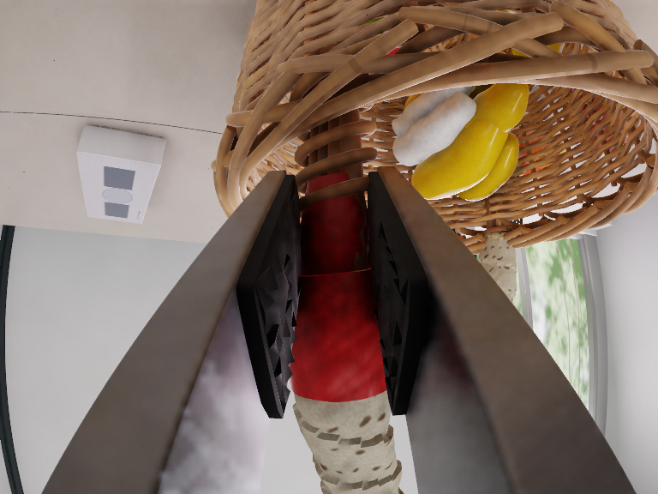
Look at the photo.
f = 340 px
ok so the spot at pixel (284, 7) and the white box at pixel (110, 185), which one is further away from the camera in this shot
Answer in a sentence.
The white box at pixel (110, 185) is more distant.
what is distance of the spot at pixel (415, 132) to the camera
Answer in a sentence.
It's about 194 millimeters away.
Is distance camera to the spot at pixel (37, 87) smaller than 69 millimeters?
No.
